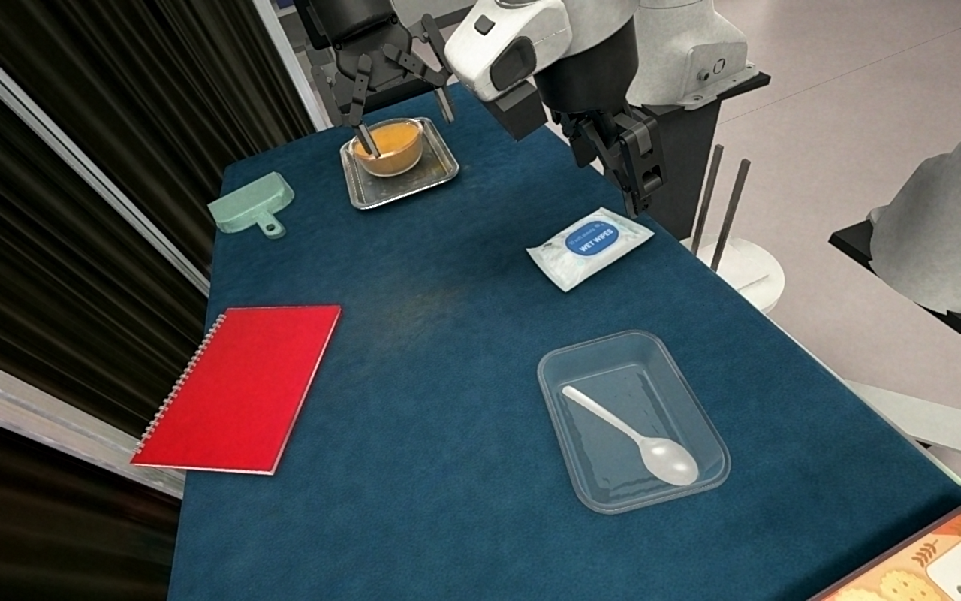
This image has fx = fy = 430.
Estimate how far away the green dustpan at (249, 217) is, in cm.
70.4
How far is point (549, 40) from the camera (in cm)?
25.7
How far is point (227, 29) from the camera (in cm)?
90.1
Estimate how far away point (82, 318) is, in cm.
57.2
